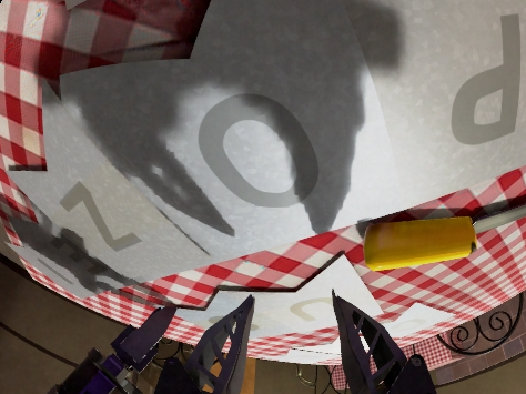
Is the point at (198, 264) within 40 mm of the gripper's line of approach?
no

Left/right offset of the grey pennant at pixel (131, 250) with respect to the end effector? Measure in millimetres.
126 left

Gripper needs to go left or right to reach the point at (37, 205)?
left

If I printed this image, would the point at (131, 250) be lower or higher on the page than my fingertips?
higher

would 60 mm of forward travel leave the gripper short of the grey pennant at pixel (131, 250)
no

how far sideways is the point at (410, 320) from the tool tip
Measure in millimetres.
174 right

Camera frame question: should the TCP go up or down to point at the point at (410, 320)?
down

